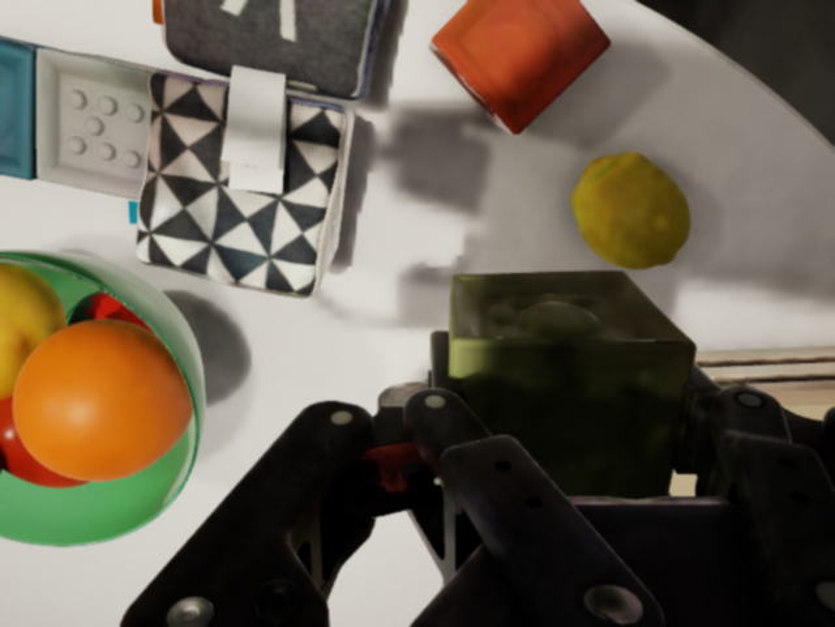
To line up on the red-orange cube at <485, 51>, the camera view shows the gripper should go up.
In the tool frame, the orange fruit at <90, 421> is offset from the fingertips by 0.163m left, 0.050m down and 0.051m forward.
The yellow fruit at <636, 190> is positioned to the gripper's right.
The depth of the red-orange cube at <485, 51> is 0.249m.
